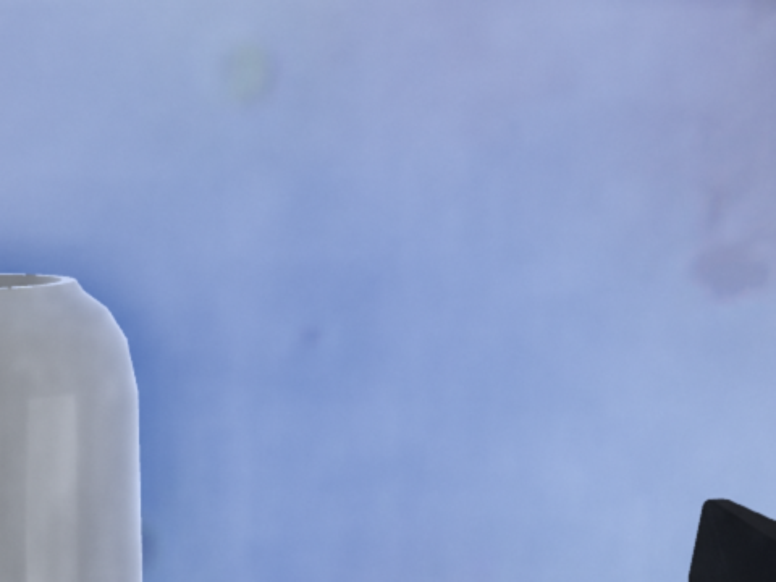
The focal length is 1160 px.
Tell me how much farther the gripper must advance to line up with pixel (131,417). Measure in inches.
About 2.6in
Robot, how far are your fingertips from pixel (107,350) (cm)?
About 7.3cm
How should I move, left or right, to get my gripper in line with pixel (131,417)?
Left
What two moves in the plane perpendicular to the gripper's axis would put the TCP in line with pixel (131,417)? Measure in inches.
Left 1.2in; down 0.9in
